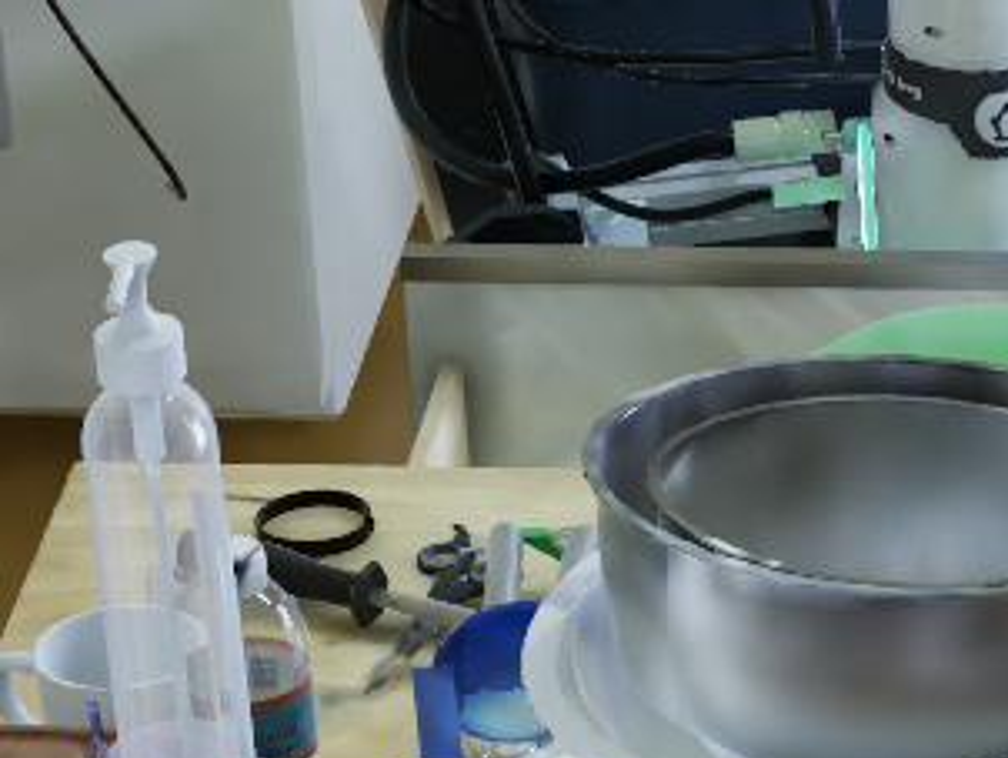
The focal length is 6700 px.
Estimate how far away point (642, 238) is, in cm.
402.2
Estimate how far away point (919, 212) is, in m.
3.88
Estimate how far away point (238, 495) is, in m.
3.45
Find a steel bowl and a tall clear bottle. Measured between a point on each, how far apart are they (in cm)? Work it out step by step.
Steel bowl: pixel (942, 559), depth ~ 273.3 cm
Tall clear bottle: pixel (155, 515), depth ~ 275.8 cm
Difference in the image plane ~ 32.5 cm
Depth difference = 275.8 - 273.3 = 2.5 cm
Total distance = sqrt(difference in the image plane**2 + depth difference**2) = sqrt(32.5**2 + 2.5**2) = 32.6 cm
